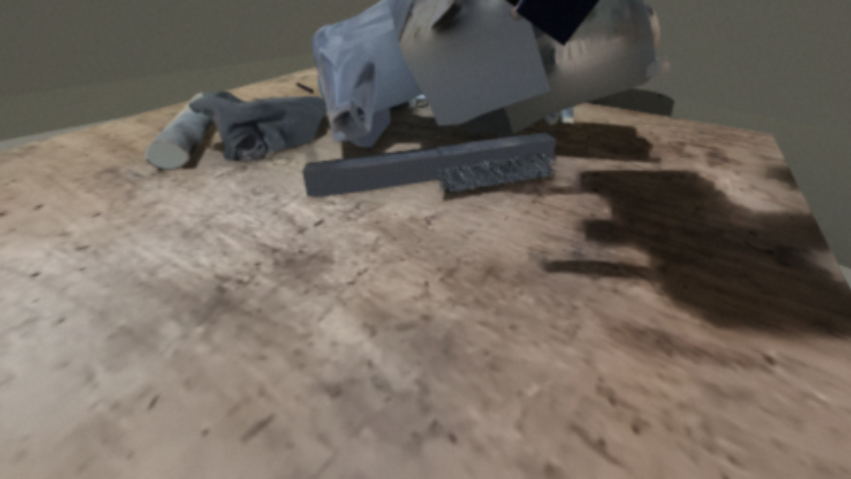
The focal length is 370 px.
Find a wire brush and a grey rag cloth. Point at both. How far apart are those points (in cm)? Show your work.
Wire brush: pixel (474, 163), depth ≈ 32.0 cm
Grey rag cloth: pixel (257, 137), depth ≈ 34.5 cm
Difference in the image plane ≈ 20.3 cm
Depth difference = 34.5 - 32.0 = 2.5 cm
Straight-line distance = sqrt(difference in the image plane^2 + depth difference^2) = sqrt(20.3^2 + 2.5^2) = 20.5 cm
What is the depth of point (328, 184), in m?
0.286
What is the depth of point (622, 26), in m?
0.292
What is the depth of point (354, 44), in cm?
34.0
